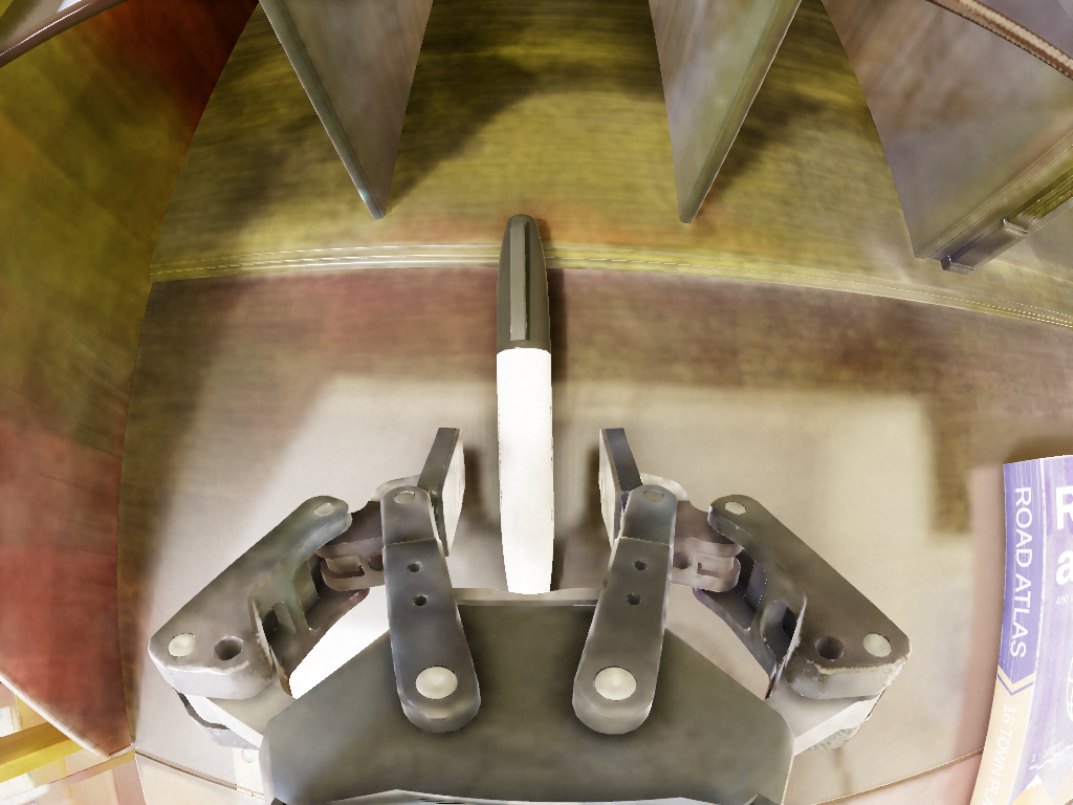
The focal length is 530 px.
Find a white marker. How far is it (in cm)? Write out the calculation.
Location: (530, 404)
Opposite edges: (500, 471), (553, 470)
Size in pixels = √((553 - 500)² + (471 - 470)²) = 53 px
Real size ≈ 1.7 cm
Distance from the camera = focal length · real size / size in pixels = 530 · 1.7 / 53 = 17.0 cm
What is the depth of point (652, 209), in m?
0.196
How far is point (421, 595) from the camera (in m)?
0.085
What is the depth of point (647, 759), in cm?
6.1
